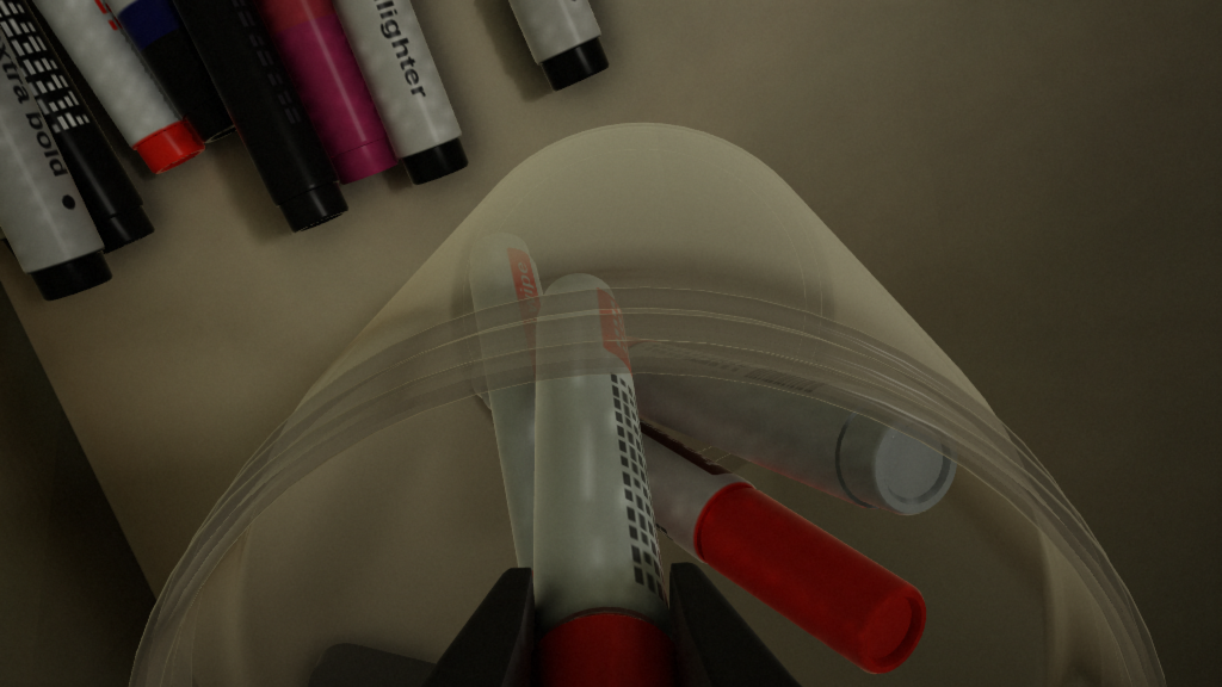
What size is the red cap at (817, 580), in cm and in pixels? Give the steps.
Actual size ≈ 4.1 cm
Edge pixels: (712, 510), (916, 646)
Apparent size = √((916 − 712)² + (646 − 510)²) = 245 px
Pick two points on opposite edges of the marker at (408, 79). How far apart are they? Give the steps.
Actual size ≈ 1.7 cm
Edge pixels: (371, 95), (436, 68)
Apparent size = √((436 − 371)² + (95 − 68)²) = 70 px
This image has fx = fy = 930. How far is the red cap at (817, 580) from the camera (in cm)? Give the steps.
Depth = focal length × actual size ÷ apparent size = 930 × 4.1 ÷ 245 = 15.6 cm
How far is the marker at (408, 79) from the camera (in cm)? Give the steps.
Depth = focal length × actual size ÷ apparent size = 930 × 1.7 ÷ 70 = 22.6 cm
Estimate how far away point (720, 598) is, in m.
0.098
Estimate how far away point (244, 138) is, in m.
0.211
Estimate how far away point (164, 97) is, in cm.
22.2
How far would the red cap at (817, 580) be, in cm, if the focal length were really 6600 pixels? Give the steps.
Depth = focal length × actual size ÷ apparent size = 6600 × 4.1 ÷ 245 = 110.4 cm
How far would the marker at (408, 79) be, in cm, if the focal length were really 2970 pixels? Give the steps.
Depth = focal length × actual size ÷ apparent size = 2970 × 1.7 ÷ 70 = 72.1 cm
